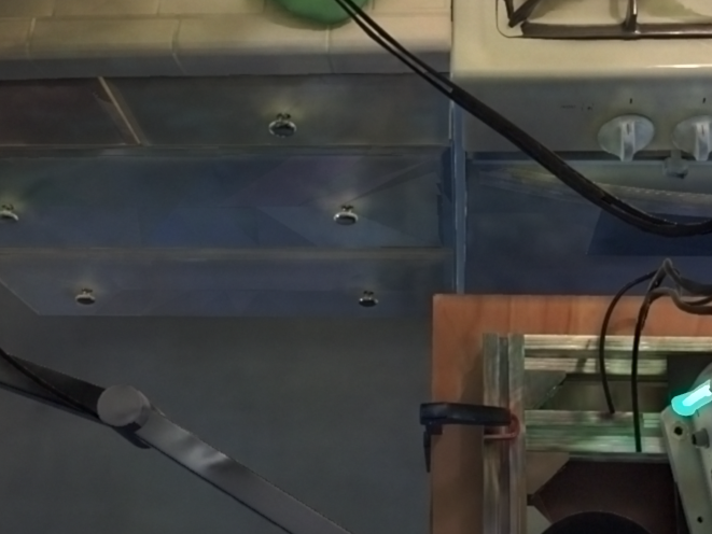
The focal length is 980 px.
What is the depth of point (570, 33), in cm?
96.9
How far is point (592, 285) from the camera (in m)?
1.386
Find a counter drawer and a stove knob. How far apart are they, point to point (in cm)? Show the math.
Counter drawer: at (63, 204), depth ≈ 133.6 cm
Stove knob: at (620, 128), depth ≈ 98.7 cm
Offset in the image plane ≈ 68.4 cm
Depth offset = 133.6 - 98.7 = 34.9 cm
Total distance = √(offset in the image plane² + depth offset²) = √(68.4² + 34.9²) = 76.8 cm
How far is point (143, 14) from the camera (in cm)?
101.0
